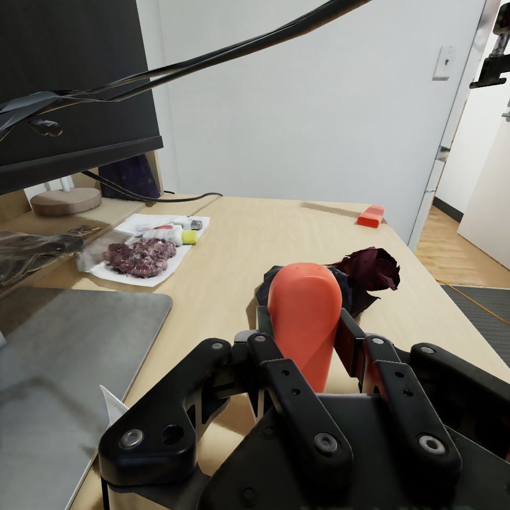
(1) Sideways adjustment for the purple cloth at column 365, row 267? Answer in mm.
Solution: Right: 91 mm
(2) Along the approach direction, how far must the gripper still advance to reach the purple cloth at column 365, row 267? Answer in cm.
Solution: 12.1 cm
